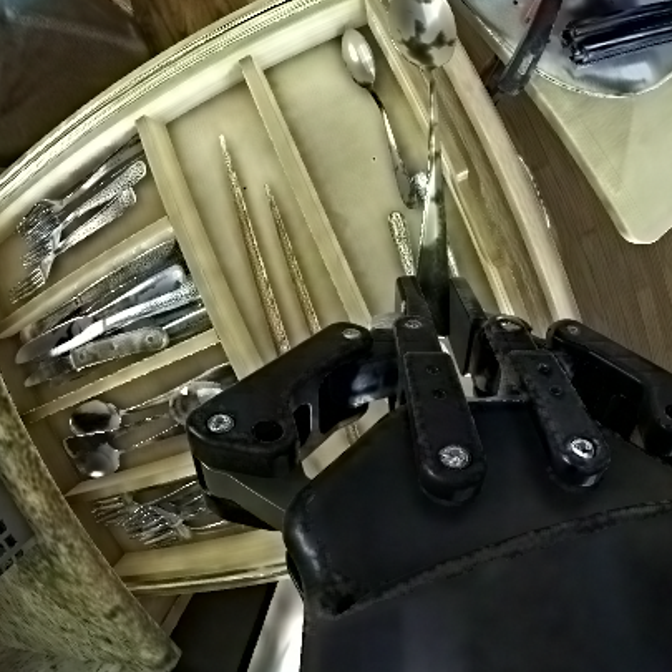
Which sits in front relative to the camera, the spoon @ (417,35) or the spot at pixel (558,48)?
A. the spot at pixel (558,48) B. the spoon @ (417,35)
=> B
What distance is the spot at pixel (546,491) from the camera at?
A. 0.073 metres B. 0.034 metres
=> A
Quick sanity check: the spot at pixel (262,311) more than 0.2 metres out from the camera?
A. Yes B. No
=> A
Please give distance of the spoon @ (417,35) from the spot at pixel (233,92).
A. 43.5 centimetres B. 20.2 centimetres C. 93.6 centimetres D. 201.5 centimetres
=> B
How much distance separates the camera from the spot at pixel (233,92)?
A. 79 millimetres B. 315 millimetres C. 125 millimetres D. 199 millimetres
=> B
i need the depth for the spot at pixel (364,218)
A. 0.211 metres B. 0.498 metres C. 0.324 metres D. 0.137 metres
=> C
